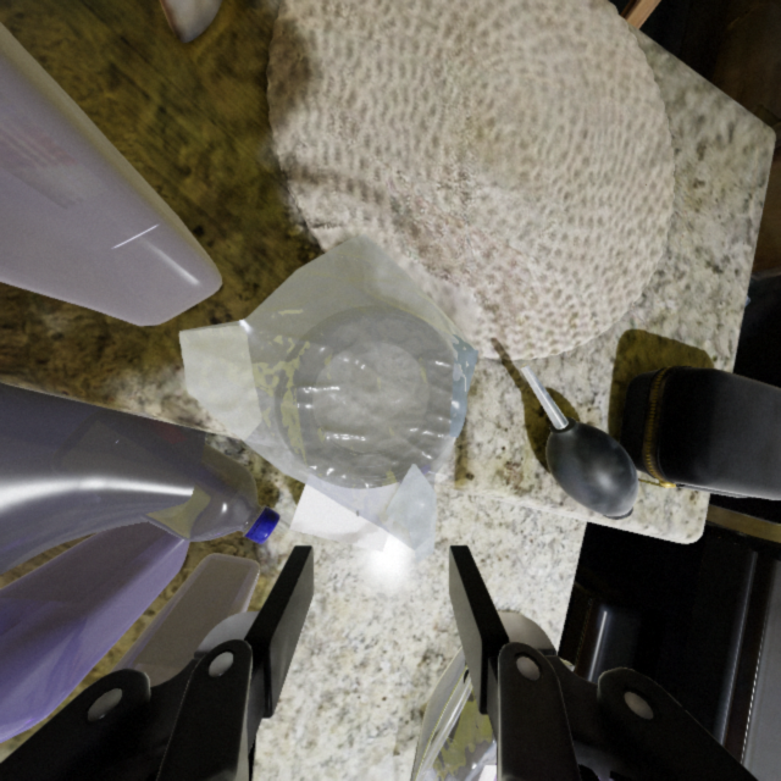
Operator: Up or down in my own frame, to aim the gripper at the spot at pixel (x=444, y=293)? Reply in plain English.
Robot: In the gripper's own frame, the vertical direction toward the spot at pixel (x=444, y=293) is up.
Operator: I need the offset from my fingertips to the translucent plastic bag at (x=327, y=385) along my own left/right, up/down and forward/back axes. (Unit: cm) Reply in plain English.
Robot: 3.6 centimeters to the left, 7.1 centimeters up and 5.5 centimeters forward to reach the translucent plastic bag at (x=327, y=385).
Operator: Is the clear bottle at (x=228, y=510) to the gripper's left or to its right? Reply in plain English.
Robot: From what I can see, left.
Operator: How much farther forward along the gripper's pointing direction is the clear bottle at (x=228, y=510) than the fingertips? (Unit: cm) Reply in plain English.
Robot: 11.7 centimeters in the pointing direction.
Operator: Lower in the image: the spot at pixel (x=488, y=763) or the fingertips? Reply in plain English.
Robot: The spot at pixel (x=488, y=763) is lower in the image.
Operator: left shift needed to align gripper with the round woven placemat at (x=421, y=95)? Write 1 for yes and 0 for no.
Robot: 0
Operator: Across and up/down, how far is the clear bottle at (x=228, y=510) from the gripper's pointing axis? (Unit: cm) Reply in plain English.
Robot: In the gripper's own frame, pointing the fingers straight at the clear bottle at (x=228, y=510) calls for a shift of 14.2 centimeters to the left and 4.4 centimeters down.
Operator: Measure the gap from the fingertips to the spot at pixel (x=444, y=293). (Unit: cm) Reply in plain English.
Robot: My estimate: 18.2 centimeters.
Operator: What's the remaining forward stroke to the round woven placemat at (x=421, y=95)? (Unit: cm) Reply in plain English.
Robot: That'd be 11.1 centimeters.
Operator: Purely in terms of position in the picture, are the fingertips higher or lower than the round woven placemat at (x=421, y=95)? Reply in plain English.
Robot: The fingertips are lower in the picture.
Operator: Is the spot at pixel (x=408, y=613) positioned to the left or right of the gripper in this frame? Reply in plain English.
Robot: It's right for the spot at pixel (x=408, y=613).
